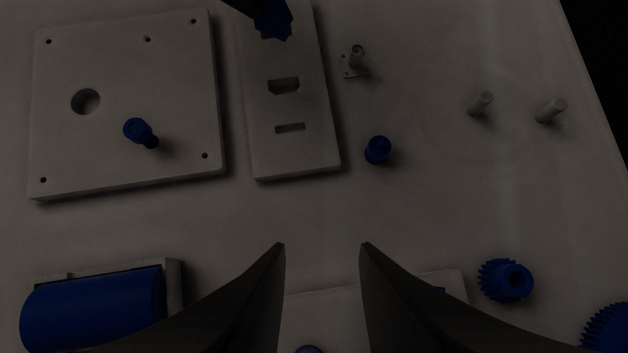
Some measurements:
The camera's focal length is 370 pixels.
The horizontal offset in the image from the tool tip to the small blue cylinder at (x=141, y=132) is 0.092 m left.
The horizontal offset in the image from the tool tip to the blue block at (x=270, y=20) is 0.025 m left.
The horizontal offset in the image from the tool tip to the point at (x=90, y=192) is 0.129 m left.
